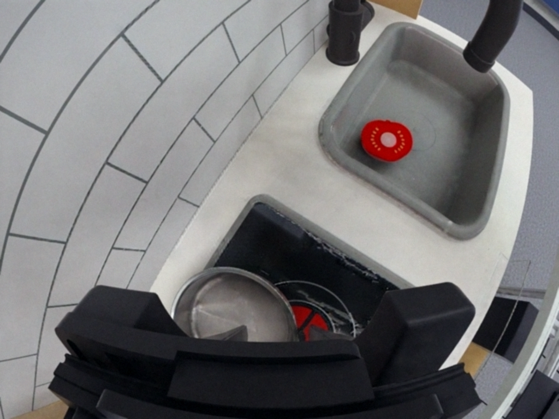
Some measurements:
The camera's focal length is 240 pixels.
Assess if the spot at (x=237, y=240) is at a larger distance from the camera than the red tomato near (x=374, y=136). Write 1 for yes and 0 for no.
0

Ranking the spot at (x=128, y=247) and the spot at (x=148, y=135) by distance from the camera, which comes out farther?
the spot at (x=128, y=247)

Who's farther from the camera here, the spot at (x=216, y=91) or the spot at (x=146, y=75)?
the spot at (x=216, y=91)

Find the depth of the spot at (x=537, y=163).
0.710 meters

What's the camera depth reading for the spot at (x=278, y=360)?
0.031 meters

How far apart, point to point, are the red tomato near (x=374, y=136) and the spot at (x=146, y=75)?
0.219 meters

